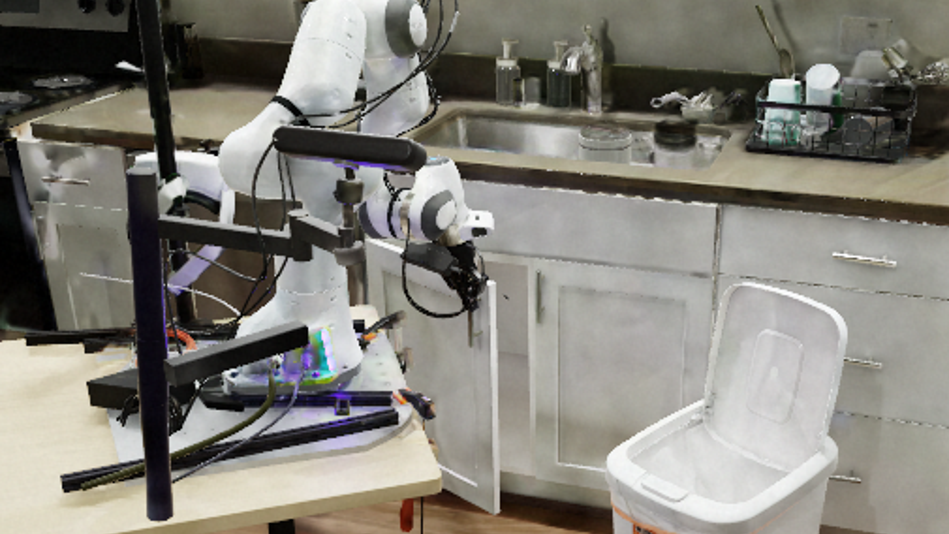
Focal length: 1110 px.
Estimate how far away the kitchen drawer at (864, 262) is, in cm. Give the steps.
True size ≈ 15.4 cm
Opposite edges: (862, 289), (870, 218)
Apparent size = sqrt((870 - 862)^2 + (289 - 218)^2) = 71 px
Distance from the camera = focal length * true size / apparent size = 1110 * 15.4 / 71 = 240.8 cm
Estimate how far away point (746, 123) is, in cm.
279.6
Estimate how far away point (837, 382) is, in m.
1.963
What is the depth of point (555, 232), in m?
2.453
